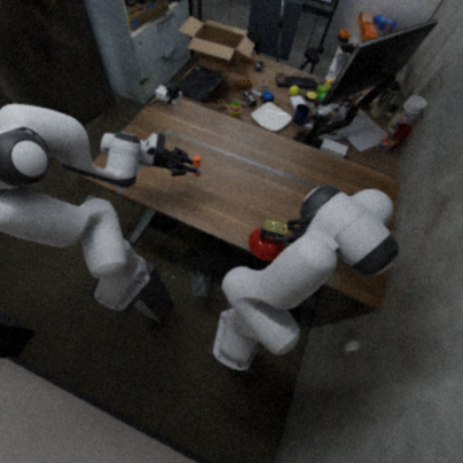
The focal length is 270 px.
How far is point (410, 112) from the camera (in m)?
1.58
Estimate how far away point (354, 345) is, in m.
1.22
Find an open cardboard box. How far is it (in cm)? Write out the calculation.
Pixel: (222, 41)
Endpoints: (179, 31), (252, 52)
Size in pixels = sqrt((252 - 179)^2 + (52 - 31)^2) = 76 px
Real size: about 50.7 cm
Distance from the camera = focal length * real size / size in pixels = 270 * 50.7 / 76 = 180.1 cm
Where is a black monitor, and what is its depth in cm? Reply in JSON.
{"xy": [359, 75], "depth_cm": 146.8}
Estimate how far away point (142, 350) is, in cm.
175.4
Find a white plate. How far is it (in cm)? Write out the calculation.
Pixel: (272, 122)
Endpoints: (258, 108), (284, 125)
Size in pixels = sqrt((284 - 258)^2 + (125 - 108)^2) = 31 px
Real size: about 19.9 cm
Distance from the camera = focal length * real size / size in pixels = 270 * 19.9 / 31 = 173.3 cm
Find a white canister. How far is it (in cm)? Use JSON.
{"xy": [413, 106], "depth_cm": 155.1}
